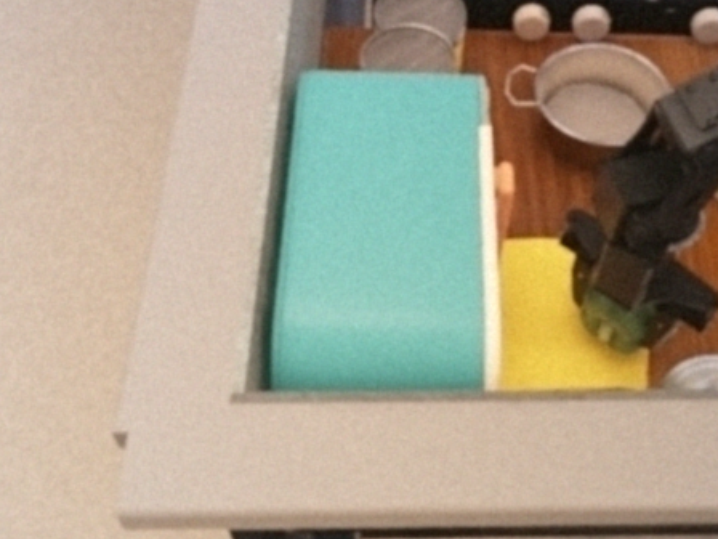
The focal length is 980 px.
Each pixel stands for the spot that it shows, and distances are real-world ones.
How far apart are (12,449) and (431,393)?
105.7 centimetres

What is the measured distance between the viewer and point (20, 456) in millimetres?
1340

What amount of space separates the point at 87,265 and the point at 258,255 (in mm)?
1095

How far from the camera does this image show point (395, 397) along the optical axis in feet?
1.42

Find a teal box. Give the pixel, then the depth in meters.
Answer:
(428, 287), 0.478 meters

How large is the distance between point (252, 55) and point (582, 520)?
0.31 meters

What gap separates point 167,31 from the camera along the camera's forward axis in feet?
5.85

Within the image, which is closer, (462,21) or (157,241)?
(157,241)

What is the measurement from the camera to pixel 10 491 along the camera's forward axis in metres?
1.31

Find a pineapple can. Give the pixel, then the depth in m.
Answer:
(457,34), 0.706 m

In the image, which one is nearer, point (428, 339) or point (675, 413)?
point (675, 413)

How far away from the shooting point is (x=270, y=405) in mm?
432

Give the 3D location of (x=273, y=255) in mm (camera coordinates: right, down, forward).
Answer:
(-45, -7, 524)

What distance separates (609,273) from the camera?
0.53m

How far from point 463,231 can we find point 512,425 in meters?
0.11

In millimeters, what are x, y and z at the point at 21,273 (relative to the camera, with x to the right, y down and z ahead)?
(-506, 6, 1501)

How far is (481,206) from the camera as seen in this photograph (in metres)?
0.51

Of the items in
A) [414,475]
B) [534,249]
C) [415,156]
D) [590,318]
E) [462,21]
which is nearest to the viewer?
[414,475]

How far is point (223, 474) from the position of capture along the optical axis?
0.41m

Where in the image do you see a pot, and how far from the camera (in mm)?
(587, 119), 728 mm
